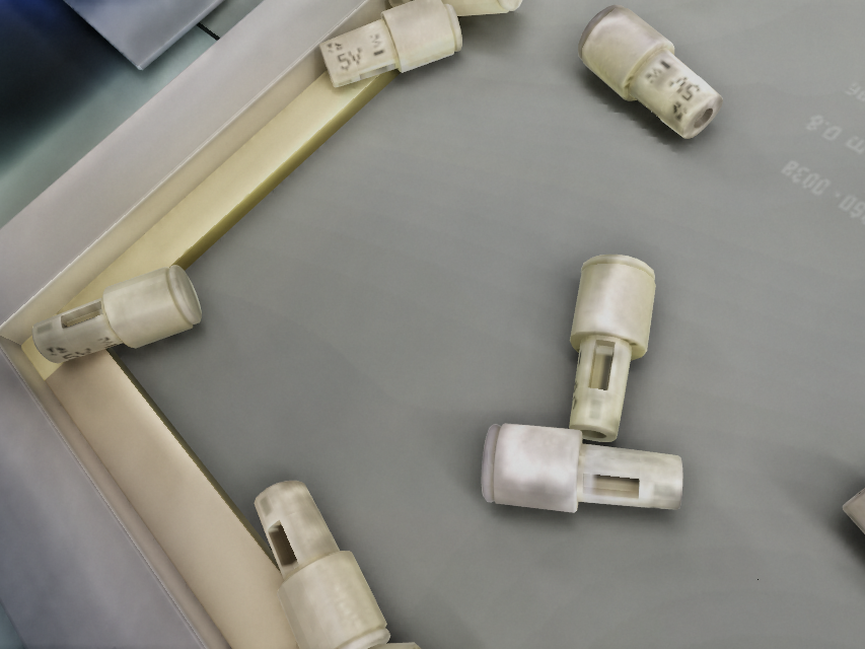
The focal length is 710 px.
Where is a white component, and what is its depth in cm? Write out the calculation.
Pixel: (532, 457)
Edge pixels: (481, 460), (682, 483)
Span in the image = √((682 − 481)² + (483 − 460)²) = 202 px
Real span ≈ 4.4 cm
Distance = focal length × real span / span in the image = 710 × 4.4 / 202 = 15.5 cm
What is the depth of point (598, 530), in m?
0.172
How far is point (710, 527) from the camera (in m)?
0.167
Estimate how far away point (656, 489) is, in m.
0.157
